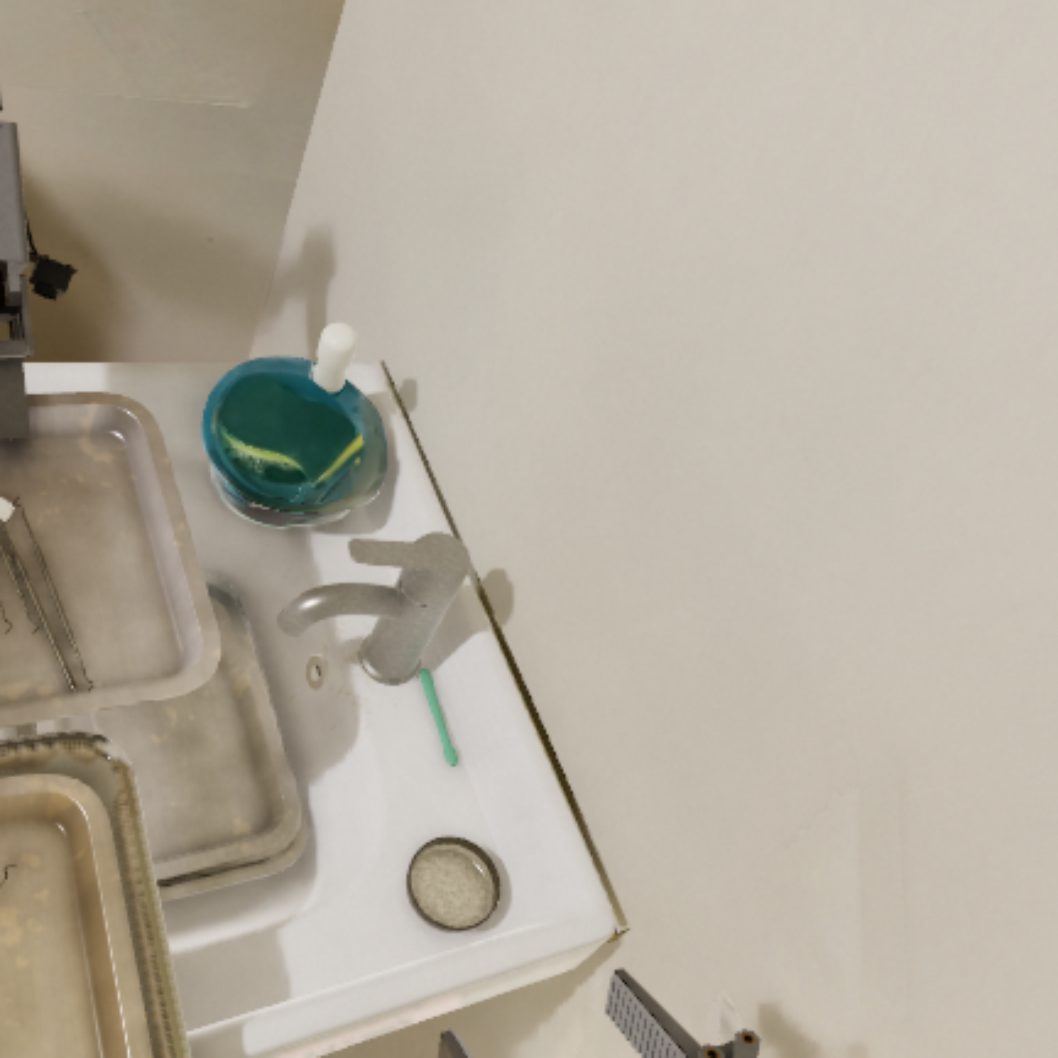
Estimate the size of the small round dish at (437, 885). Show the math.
Actual size ≈ 7.2 cm
Edge pixels: (453, 837), (453, 933)
Size in the image = 933 − 837 = 96 px
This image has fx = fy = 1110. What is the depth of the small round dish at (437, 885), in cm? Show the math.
Depth = focal length × actual size ÷ size in the image = 1110 × 7.2 ÷ 96 = 83.2 cm
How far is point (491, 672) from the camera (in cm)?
94.0
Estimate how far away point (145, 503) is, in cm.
81.5
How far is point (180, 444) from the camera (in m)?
1.03
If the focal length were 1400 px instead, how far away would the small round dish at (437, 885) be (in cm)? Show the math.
Depth = focal length × actual size ÷ size in the image = 1400 × 7.2 ÷ 96 = 105.0 cm
